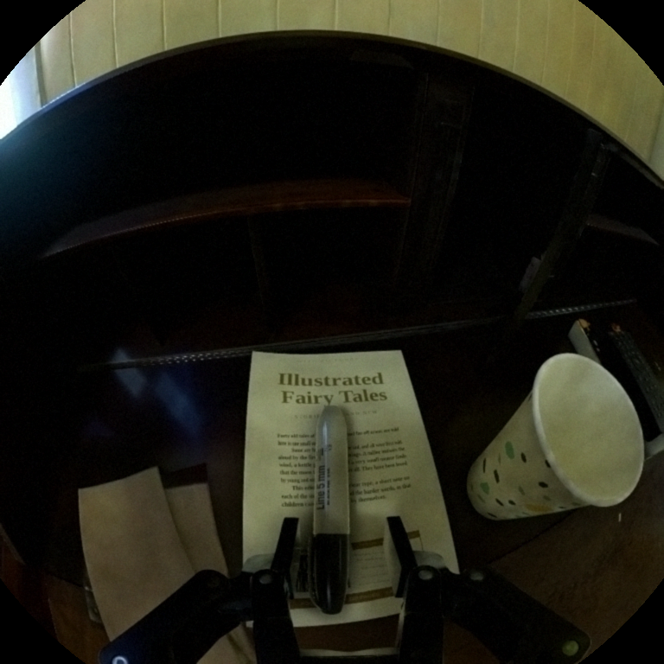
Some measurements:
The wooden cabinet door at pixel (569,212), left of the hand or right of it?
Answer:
Right.
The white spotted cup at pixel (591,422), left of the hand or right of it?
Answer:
Right.
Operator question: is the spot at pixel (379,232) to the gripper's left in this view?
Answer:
Nope.
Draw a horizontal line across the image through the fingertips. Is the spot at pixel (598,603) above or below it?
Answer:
Below.
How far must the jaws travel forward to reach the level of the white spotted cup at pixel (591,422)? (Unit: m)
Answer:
Around 0.006 meters.
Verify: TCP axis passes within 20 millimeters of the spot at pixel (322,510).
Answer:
Yep.
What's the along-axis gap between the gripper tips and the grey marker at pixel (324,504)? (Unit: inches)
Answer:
Around 0.8 inches.
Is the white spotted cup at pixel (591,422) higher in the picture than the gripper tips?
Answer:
Yep.
